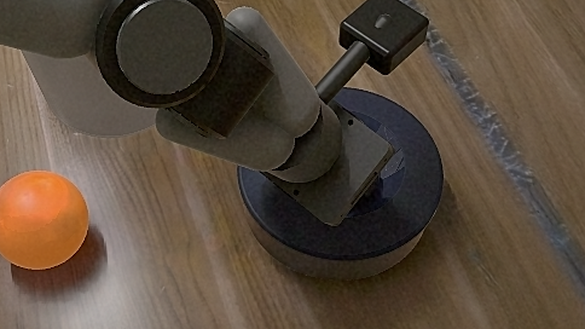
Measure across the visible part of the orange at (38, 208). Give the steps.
Actual size ≈ 7.4 cm
Opposite edges: (38, 170), (38, 269)
Size in pixels = 269 − 170 = 99 px
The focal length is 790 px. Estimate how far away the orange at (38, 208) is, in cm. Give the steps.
Depth = focal length × actual size / size in pixels = 790 × 7.4 / 99 = 59.1 cm
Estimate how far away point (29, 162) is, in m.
0.684
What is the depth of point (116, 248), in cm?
63.3
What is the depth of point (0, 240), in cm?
58.1
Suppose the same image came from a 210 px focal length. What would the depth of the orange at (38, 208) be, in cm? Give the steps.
Depth = focal length × actual size / size in pixels = 210 × 7.4 / 99 = 15.7 cm
